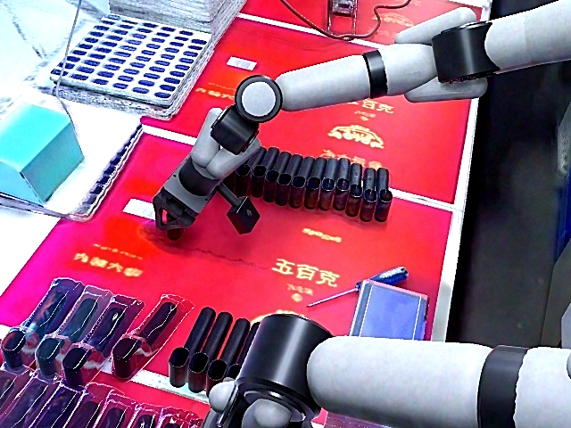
Seen from the camera, the spot at pixel (514, 386) lies at a depth of 0.398 metres.
Depth comparison of the blue box seen at (42, 152) and the grid tray seen at (119, 60): the farther is the grid tray.
The estimated depth of the spot at pixel (152, 33) from the camera is 1.493 metres.
The estimated depth of the spot at pixel (411, 30) from the camera is 0.940 metres.
In this image, the depth of the spot at pixel (215, 9) is roughly 1.536 metres.
Measured from the camera, the spot at pixel (336, 367) is 0.465 metres away.
